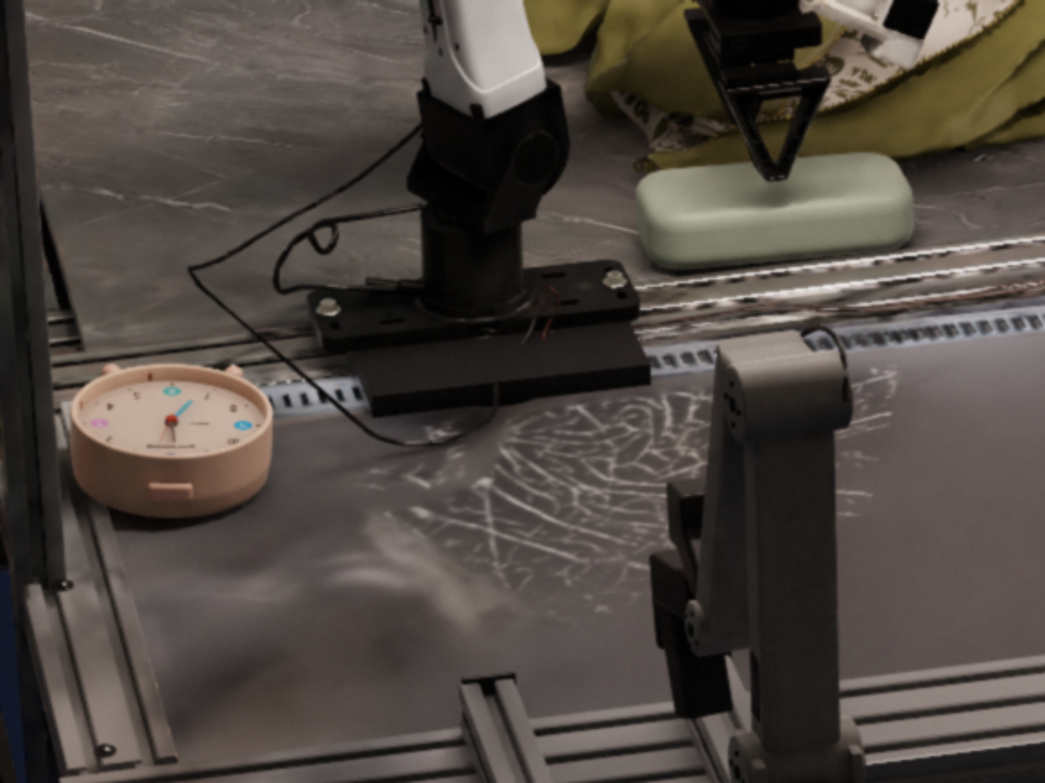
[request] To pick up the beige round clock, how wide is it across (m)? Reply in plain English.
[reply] Best guess: 0.12 meters.
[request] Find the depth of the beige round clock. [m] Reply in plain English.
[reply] 3.25 meters or so.
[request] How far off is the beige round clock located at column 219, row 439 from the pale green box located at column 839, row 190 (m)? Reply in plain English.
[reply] I get 0.48 meters.
